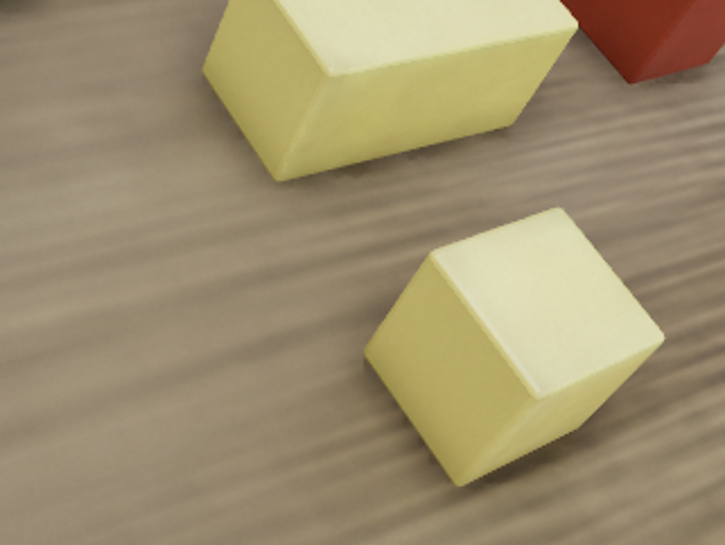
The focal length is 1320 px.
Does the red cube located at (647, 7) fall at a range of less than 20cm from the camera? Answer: No
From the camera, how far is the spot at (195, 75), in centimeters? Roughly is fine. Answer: 24cm
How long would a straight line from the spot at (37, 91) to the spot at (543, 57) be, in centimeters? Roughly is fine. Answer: 9cm
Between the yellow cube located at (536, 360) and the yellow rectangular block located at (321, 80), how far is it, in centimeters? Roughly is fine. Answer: 6cm
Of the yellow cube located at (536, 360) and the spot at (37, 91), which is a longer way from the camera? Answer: The spot at (37, 91)
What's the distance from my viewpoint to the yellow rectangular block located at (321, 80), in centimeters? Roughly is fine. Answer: 21cm
